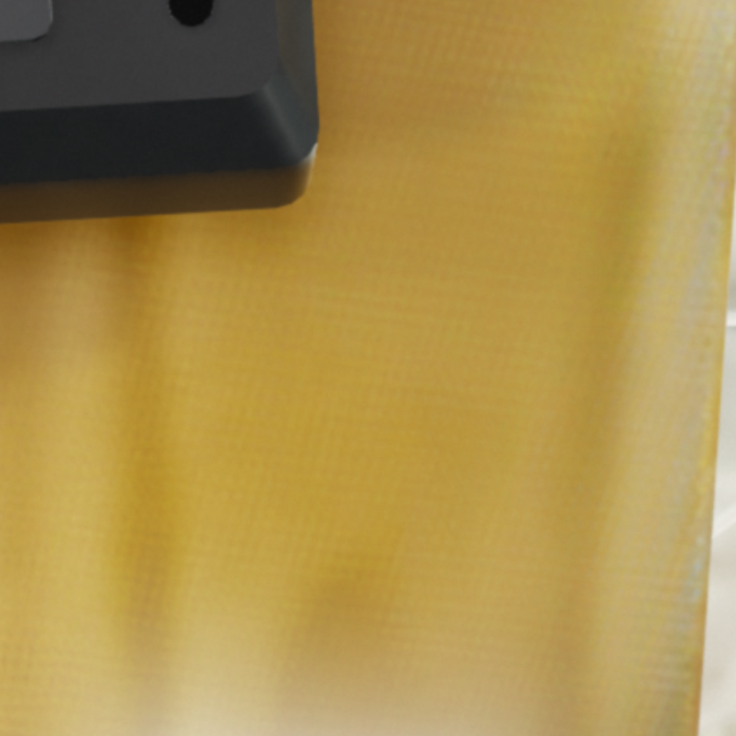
the surface at (x=222, y=180) range from camera: 0.136m
depth of the surface at (x=20, y=175): 0.132m
true distance the surface at (x=0, y=37) to the surface at (x=107, y=0): 0.013m
the surface at (x=286, y=65) depth (from camera): 0.130m
camera-to-surface at (x=0, y=37) distance: 0.126m
viewer distance to the surface at (x=102, y=37): 0.127m
